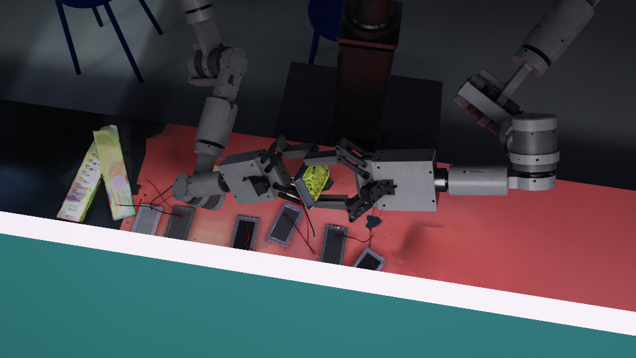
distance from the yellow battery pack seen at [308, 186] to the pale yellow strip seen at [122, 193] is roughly 0.72 meters
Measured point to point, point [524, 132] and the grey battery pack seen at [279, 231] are 0.74 meters apart.
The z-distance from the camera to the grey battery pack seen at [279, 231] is 1.39 meters.
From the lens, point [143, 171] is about 1.48 meters away.
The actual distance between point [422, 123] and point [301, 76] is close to 0.47 meters.
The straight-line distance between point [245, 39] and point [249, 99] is 0.36 meters.
